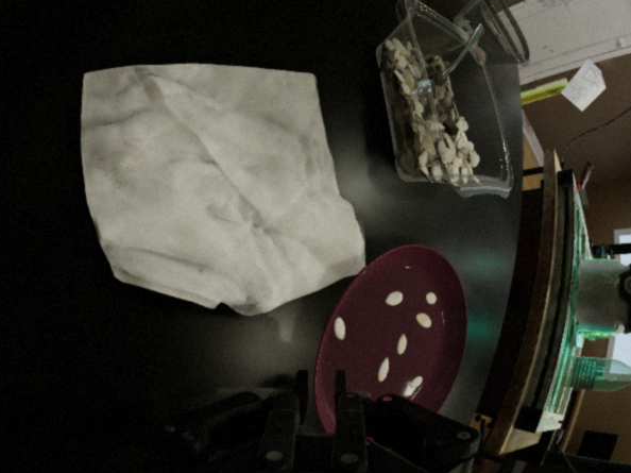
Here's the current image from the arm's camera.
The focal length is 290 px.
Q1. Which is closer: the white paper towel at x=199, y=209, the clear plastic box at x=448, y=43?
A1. the white paper towel

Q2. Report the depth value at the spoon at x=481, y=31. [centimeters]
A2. 23 centimeters

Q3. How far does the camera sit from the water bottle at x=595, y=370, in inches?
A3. 12 inches

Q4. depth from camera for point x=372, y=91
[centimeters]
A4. 24 centimeters

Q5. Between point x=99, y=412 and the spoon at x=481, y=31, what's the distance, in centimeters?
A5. 47 centimeters

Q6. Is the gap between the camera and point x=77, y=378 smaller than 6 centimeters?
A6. no

